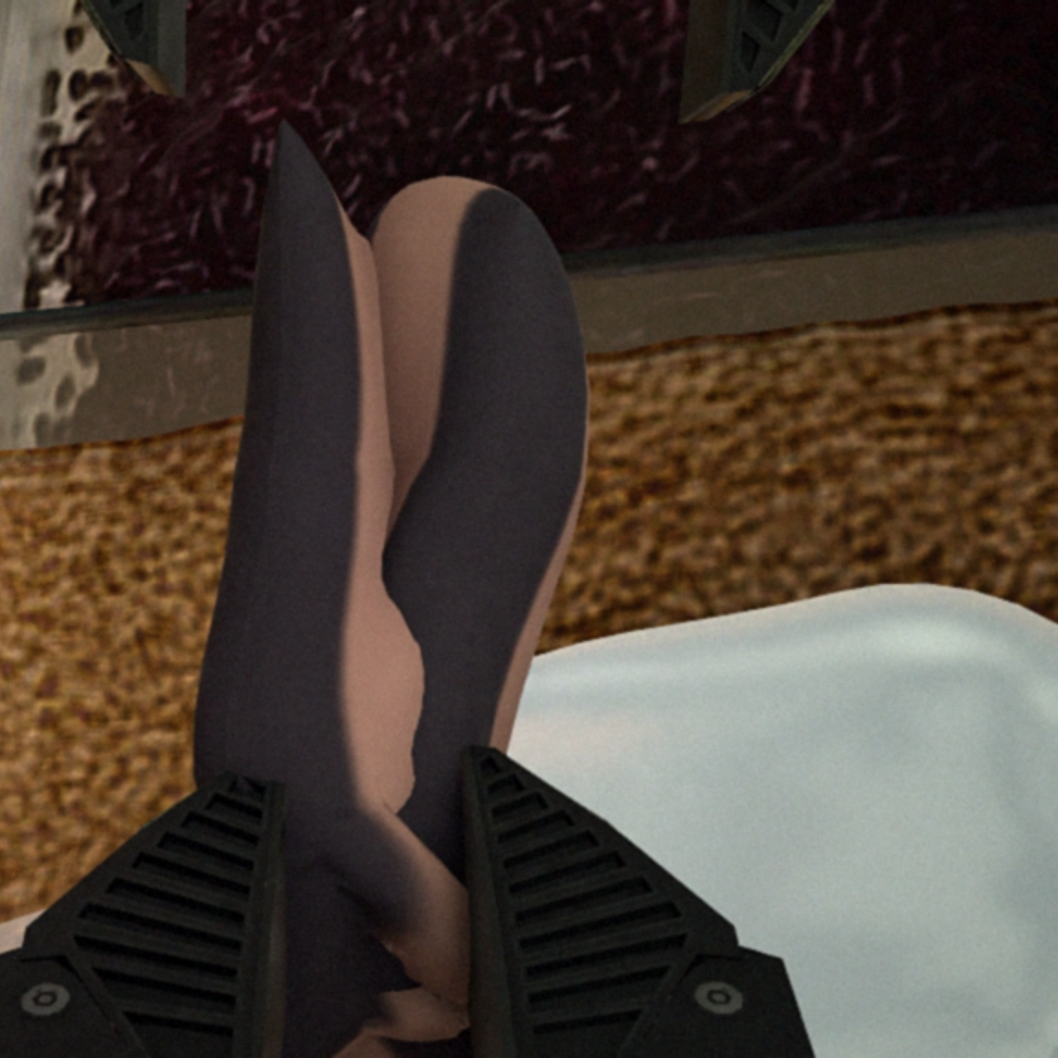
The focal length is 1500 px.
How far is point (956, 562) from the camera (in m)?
0.362
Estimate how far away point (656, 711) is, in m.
0.317
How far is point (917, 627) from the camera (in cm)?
30.7
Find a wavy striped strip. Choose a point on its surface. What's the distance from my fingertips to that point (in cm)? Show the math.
Where the fingertips would meet: at (374, 841), depth: about 19.3 cm
Wavy striped strip: at (476, 476), depth: about 19.2 cm
Forward = object depth - fingertip depth = 19.2 - 19.3 = -0.1 cm
Right of the fingertips: about 1.3 cm
Down from the fingertips: about -4.7 cm
Straight-line distance = sqrt(forward^2 + right^2 + down^2) = sqrt((-0.1)^2 + 1.3^2 + (-4.7)^2) = 4.9 cm
